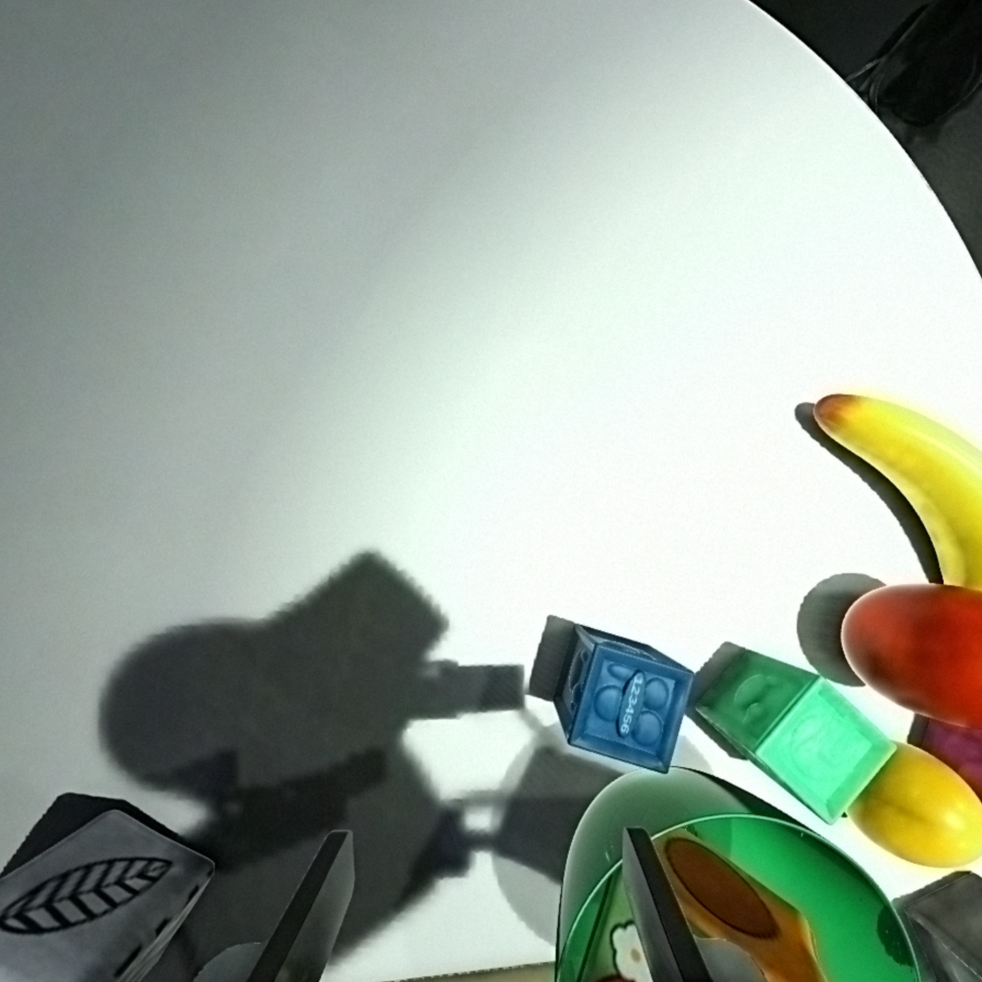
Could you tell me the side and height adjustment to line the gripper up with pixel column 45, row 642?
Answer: left 30.0 cm, then up 2.6 cm
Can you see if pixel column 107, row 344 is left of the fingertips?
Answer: yes
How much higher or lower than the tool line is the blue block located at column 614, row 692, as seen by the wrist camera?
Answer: up 1.8 cm
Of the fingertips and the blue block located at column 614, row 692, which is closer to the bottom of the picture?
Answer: the fingertips
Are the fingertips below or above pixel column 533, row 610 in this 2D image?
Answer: below
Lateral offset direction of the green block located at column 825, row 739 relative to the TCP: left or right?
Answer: right
